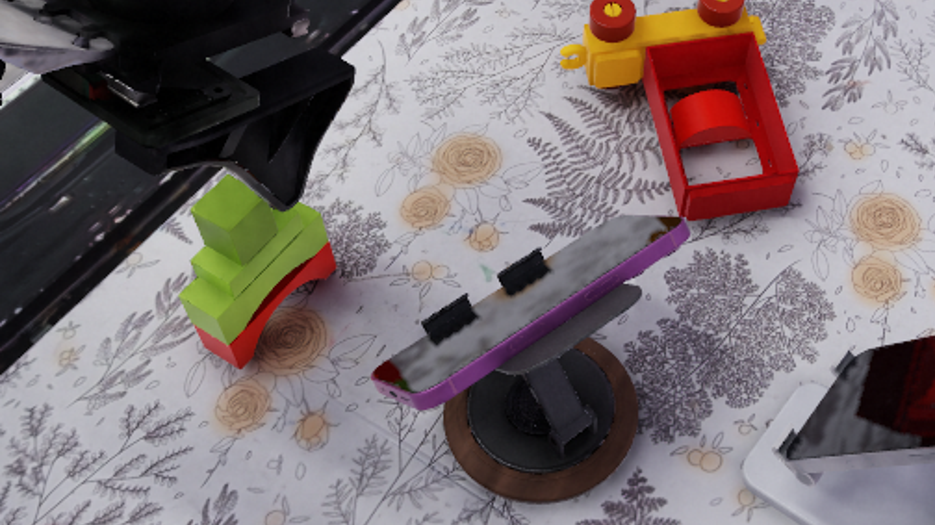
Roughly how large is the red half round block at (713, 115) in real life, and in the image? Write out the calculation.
True span ~ 4.0 cm
Opposite edges: (673, 121), (743, 111)
Span in the image = sqrt((743 - 673)**2 + (121 - 111)**2) = 71 px
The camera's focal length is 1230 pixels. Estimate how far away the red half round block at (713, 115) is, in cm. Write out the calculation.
Distance = focal length * true span / span in the image = 1230 * 4.0 / 71 = 69.3 cm
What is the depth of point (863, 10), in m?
0.787
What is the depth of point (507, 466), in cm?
58.1
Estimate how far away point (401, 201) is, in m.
0.691
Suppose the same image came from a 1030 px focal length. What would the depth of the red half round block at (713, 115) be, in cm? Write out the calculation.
Distance = focal length * true span / span in the image = 1030 * 4.0 / 71 = 58.0 cm
